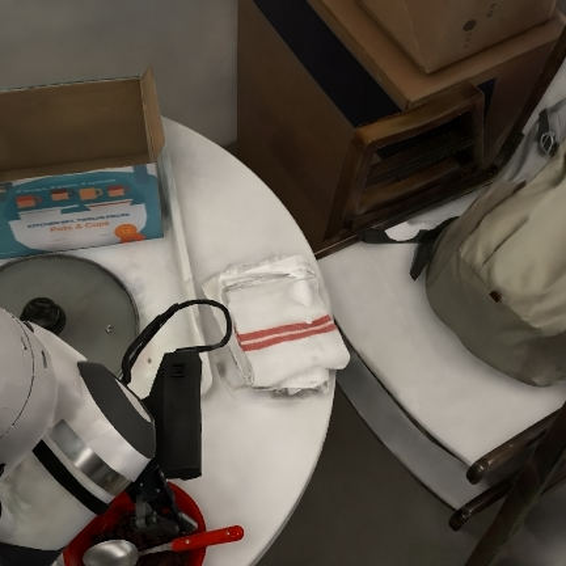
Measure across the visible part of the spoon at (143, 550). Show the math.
Physical span ≈ 19.1 cm
Edge pixels: (82, 557), (240, 539)
Apparent span = √((240 - 82)² + (557 - 539)²) = 159 px
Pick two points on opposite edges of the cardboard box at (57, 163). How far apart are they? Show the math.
Physical span ≈ 22.8 cm
Edge pixels: (47, 84), (70, 250)
Apparent span = √((70 - 47)² + (250 - 84)²) = 168 px
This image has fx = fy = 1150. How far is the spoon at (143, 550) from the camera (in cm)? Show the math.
Depth = focal length × physical span / apparent span = 1150 × 19.1 / 159 = 138.1 cm
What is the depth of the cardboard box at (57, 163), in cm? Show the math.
Depth = focal length × physical span / apparent span = 1150 × 22.8 / 168 = 156.1 cm
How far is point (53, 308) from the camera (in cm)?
148.2
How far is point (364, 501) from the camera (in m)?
2.236
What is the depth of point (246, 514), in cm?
141.0
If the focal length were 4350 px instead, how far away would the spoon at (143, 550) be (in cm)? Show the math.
Depth = focal length × physical span / apparent span = 4350 × 19.1 / 159 = 522.5 cm
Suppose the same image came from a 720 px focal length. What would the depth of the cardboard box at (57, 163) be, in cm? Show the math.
Depth = focal length × physical span / apparent span = 720 × 22.8 / 168 = 97.7 cm
